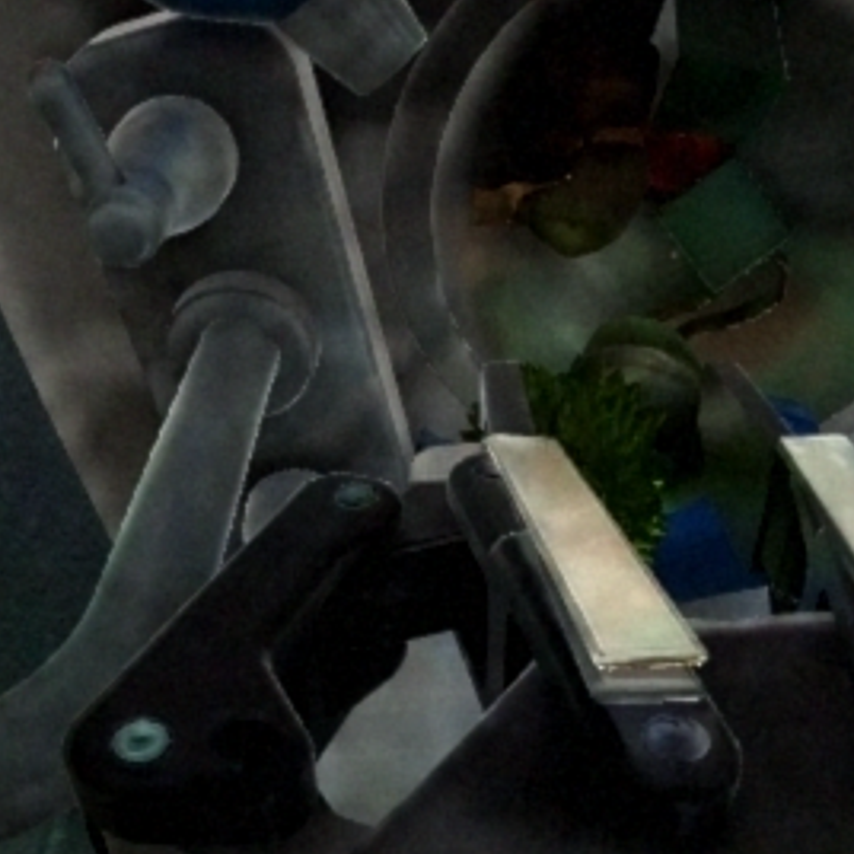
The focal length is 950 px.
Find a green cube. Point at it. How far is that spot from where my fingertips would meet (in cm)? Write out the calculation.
Where the fingertips would meet: pixel (606, 408), depth ≈ 17.3 cm
Green cube: pixel (721, 215), depth ≈ 26.1 cm
Ahead = object depth - fingertip depth = 26.1 - 17.3 = 8.8 cm
Right of the fingertips ≈ 5.2 cm
Down from the fingertips ≈ -5.6 cm
Total distance = √(ahead² + right² + down²) = √(8.8² + 5.2² + (-5.6)²) = 11.7 cm
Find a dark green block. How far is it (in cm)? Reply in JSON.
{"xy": [737, 87], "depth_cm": 22.7}
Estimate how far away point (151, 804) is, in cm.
7.7
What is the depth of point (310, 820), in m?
0.083
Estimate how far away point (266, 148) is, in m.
0.201
